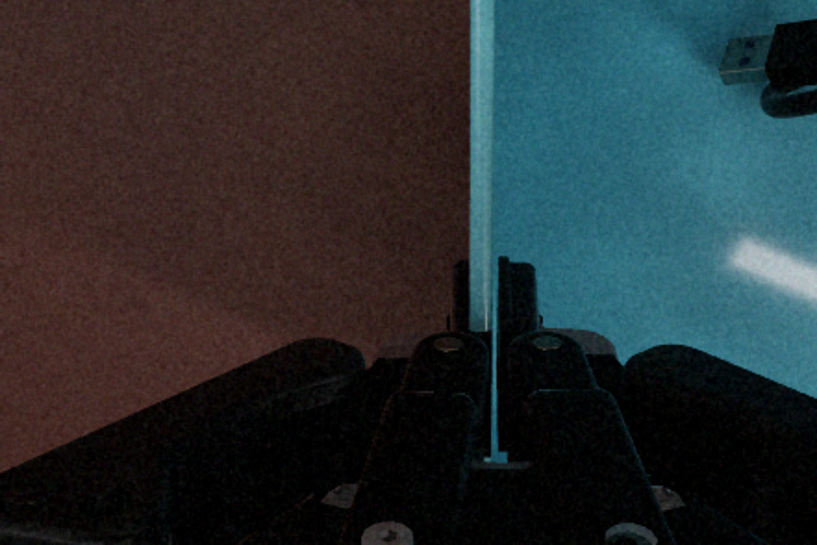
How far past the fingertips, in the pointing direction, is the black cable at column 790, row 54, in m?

Roughly 0.050 m

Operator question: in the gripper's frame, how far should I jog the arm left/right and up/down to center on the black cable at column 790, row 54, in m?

Right by 0.068 m, up by 0.041 m

